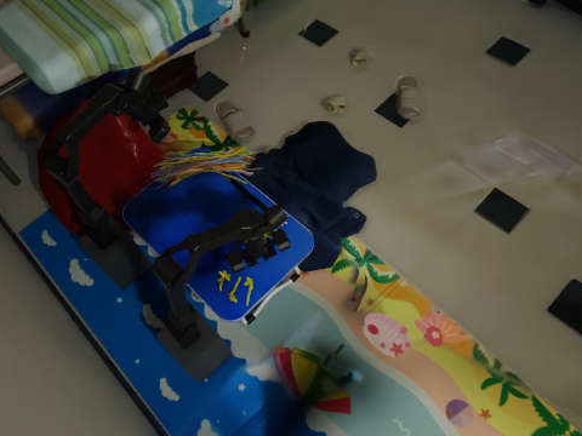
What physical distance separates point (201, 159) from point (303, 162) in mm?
435

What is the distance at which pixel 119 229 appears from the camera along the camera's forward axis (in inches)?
66.06

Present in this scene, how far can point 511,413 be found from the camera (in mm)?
1553

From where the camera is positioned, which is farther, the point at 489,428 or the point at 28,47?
the point at 28,47

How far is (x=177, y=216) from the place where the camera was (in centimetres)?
168.5

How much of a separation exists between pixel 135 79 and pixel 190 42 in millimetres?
627

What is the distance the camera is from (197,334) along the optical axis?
4.792ft

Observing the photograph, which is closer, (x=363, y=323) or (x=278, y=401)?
(x=278, y=401)

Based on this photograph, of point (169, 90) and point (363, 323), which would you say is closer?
point (363, 323)

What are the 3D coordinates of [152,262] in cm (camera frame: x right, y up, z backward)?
(-52.4, -16.7, -185.5)

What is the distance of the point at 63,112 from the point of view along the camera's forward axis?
1.823 m

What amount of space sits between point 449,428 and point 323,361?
42.5 cm

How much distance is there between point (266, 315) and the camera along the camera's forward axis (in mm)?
1735

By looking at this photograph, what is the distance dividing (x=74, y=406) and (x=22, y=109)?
1.335 m

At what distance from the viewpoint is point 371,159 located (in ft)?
6.556

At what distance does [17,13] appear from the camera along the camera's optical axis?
179.8 cm

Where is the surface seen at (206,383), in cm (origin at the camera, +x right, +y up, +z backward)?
(-27.6, -54.2, -161.8)

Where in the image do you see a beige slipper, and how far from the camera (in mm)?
[232, 119], 2134 mm
